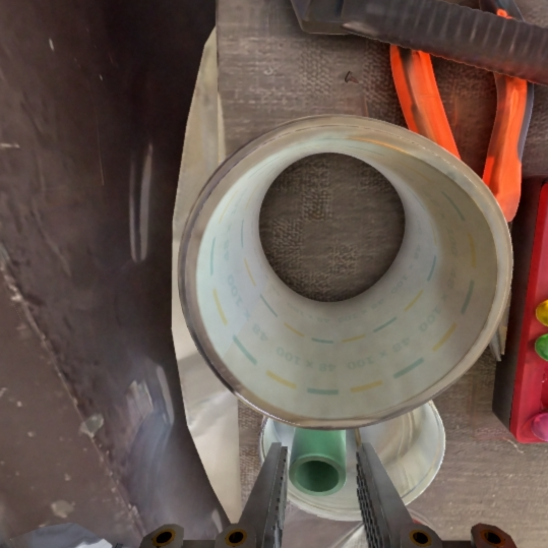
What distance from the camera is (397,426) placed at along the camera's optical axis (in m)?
0.18

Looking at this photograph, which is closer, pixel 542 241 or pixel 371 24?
pixel 371 24

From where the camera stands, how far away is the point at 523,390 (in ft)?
0.48

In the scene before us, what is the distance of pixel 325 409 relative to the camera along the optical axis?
0.306 feet

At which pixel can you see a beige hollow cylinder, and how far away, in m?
(425, 325), 0.103 m

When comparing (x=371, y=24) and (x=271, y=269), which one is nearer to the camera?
(x=371, y=24)

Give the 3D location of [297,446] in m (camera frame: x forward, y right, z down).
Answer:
(0.161, 0.013, 0.084)

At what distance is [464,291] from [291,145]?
0.07 metres

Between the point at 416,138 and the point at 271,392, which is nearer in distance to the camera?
the point at 416,138

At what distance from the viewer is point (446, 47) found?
9.5 centimetres

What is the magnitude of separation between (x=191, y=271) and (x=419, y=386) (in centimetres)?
7.2

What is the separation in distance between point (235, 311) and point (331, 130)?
62 mm

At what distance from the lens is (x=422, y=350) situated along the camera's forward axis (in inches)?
3.84

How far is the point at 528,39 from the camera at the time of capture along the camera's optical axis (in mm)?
88

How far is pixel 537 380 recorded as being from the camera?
14.4 centimetres

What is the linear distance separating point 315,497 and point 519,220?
7.23 inches

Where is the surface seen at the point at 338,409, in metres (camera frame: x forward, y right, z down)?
(0.093, 0.019, 0.039)

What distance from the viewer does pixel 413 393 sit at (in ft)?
0.29
